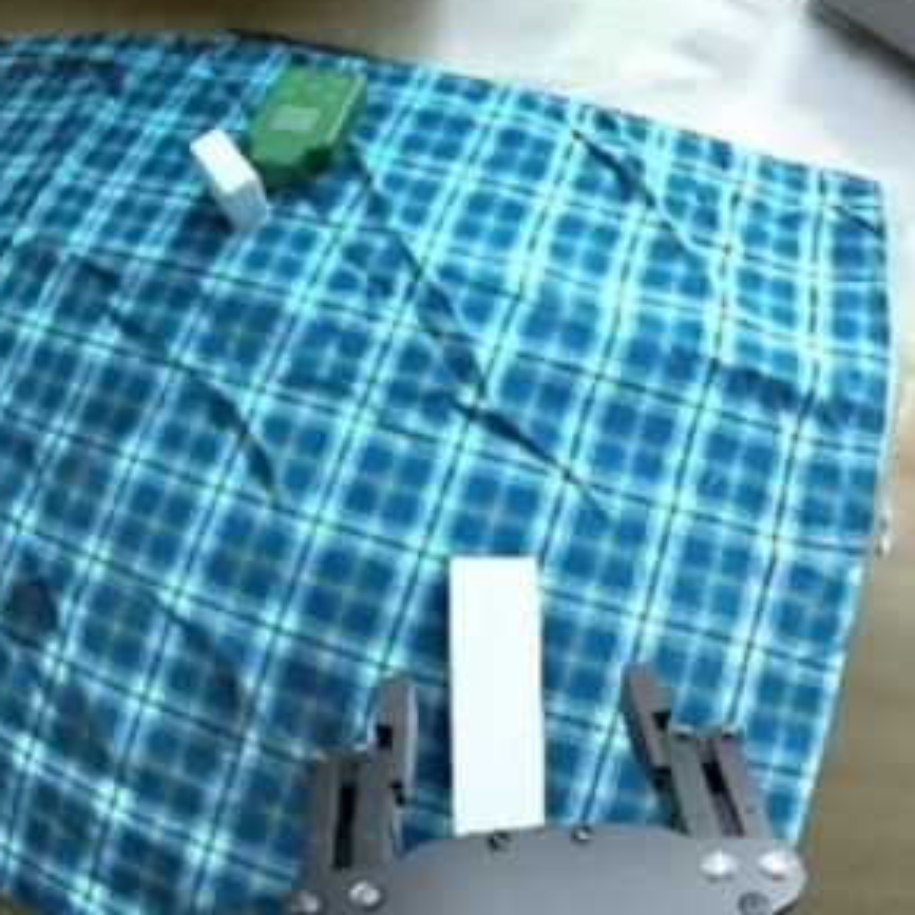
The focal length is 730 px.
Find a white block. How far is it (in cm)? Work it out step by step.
Pixel: (482, 653)
Edges: (452, 696), (540, 694)
Apparent span = √((540 - 452)² + (696 - 694)²) = 88 px
Actual span ≈ 2.7 cm
Depth = focal length · actual span / apparent span = 730 · 2.7 / 88 = 22.4 cm
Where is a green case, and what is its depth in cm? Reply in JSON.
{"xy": [315, 121], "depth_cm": 27.5}
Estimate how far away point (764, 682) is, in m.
0.23
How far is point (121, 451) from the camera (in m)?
0.24
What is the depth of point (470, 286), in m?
0.27
